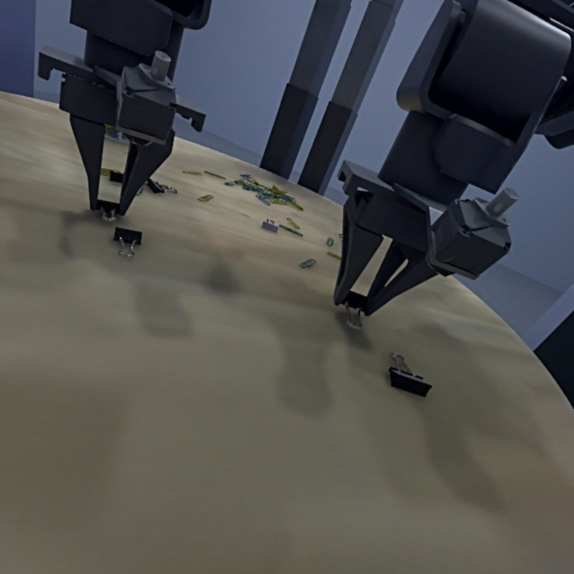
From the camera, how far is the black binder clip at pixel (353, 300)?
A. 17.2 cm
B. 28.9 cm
B. 28.9 cm
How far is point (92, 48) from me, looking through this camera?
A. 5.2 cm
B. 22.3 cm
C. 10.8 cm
B. 22.3 cm
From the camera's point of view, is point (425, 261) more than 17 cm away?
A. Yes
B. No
A. Yes
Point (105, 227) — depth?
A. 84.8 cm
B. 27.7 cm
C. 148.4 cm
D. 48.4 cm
B. 27.7 cm
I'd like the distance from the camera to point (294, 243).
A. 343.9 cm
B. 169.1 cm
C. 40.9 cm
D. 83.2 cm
C. 40.9 cm
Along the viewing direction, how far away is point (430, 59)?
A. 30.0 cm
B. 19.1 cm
B. 19.1 cm
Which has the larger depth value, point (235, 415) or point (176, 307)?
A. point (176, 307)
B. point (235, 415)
A. point (176, 307)
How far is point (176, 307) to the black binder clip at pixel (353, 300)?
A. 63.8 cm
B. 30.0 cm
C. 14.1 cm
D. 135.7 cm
C. 14.1 cm
